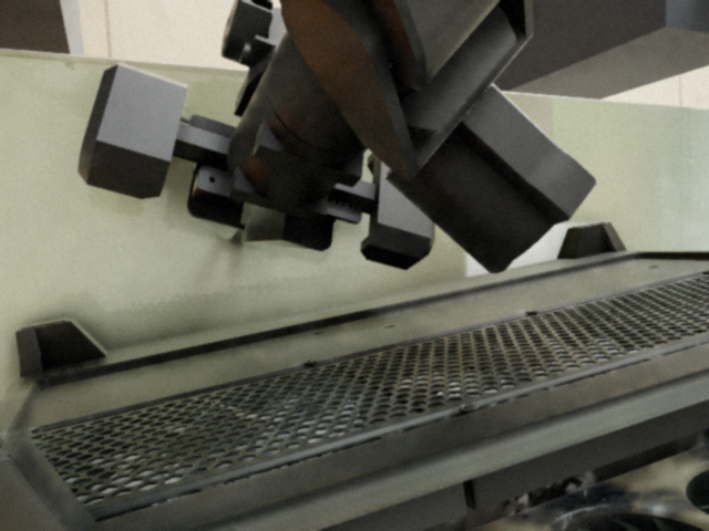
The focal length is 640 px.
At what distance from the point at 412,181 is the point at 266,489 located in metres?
0.139

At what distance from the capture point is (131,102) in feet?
0.987

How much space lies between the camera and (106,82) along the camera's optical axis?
302mm

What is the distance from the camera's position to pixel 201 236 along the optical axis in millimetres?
407

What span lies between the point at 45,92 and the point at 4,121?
0.028 m

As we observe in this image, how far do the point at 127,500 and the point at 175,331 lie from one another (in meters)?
0.247

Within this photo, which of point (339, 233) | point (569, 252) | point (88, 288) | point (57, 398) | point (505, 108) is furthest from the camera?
point (569, 252)

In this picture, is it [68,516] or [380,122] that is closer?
[68,516]

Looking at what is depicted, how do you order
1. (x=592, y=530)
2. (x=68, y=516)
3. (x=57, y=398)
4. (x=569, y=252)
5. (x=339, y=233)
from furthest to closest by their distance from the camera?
(x=569, y=252) > (x=339, y=233) > (x=592, y=530) > (x=57, y=398) > (x=68, y=516)

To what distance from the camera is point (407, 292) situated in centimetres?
44.3

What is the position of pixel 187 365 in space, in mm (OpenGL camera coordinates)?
(-86, -52, -329)

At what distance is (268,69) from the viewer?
0.268m

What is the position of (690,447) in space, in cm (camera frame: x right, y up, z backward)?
(22.5, -12.2, -42.7)

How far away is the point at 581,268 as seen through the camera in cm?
45.0

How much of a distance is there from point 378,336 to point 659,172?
0.350 m

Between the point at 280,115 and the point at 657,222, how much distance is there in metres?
0.405

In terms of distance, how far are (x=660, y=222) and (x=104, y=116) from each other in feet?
1.496

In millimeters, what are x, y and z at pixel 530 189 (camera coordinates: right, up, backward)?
(63, 27, -230)

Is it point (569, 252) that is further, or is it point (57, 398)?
point (569, 252)

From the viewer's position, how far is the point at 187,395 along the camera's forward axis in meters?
0.268

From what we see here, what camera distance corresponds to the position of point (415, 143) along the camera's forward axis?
218 millimetres

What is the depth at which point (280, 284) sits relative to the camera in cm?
42.7

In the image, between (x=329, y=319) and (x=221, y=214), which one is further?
(x=329, y=319)
